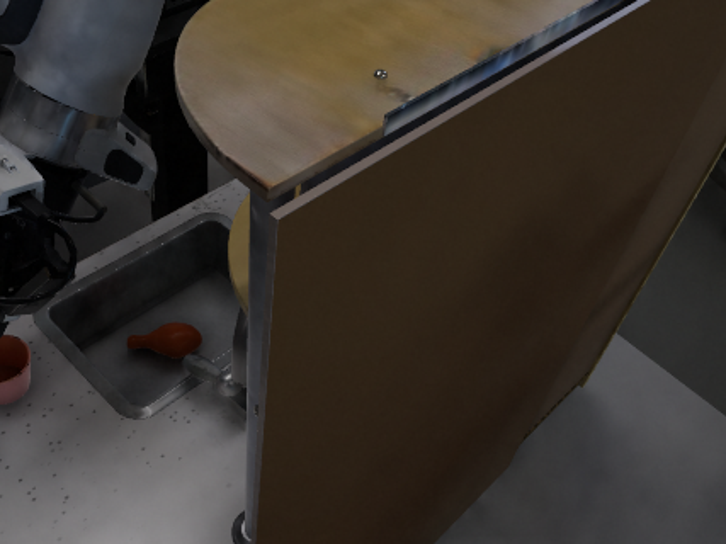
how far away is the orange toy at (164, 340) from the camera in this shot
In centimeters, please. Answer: It's 88.7 cm away.
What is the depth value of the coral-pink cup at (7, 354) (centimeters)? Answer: The coral-pink cup at (7, 354) sits about 77.9 cm away.
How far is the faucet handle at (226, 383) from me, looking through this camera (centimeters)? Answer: It's about 75.2 cm away.
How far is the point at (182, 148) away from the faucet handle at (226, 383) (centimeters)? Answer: About 54.9 cm.
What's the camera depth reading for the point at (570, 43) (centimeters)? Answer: Looks like 52.5 cm.
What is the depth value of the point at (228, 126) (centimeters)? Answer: Somewhere near 41.4 cm.
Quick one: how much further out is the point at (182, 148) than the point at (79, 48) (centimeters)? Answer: It's 59.7 cm farther away.
